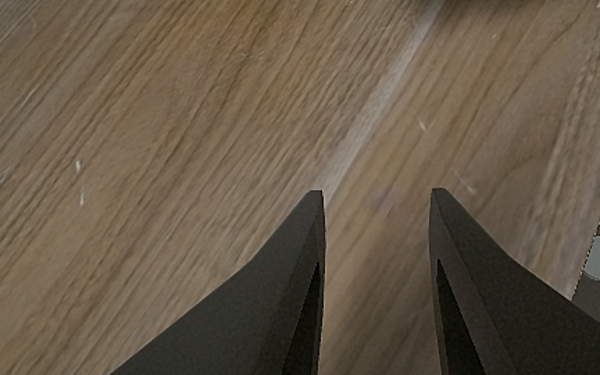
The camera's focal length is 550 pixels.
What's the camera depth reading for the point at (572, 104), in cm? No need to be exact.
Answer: 24
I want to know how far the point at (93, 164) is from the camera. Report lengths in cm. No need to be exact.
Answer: 28
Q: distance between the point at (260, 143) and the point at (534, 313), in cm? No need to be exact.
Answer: 21
